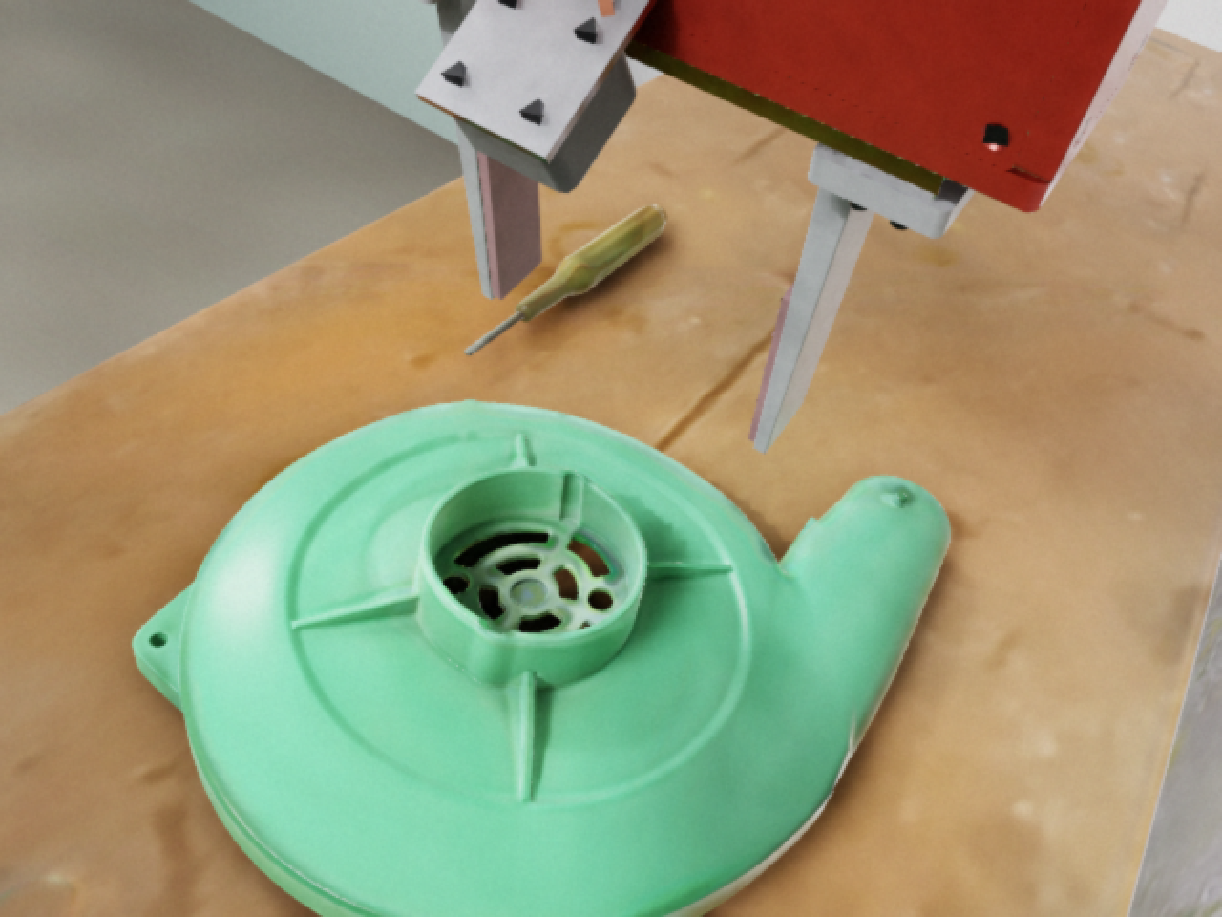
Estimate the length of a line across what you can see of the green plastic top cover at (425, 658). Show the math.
Physical span: about 20.7 cm
Endpoints: (136, 658), (903, 658)
Span in the image = 903 - 136 = 767 px
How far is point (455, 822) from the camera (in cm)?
22.8
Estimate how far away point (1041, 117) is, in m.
0.142
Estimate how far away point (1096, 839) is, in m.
0.282
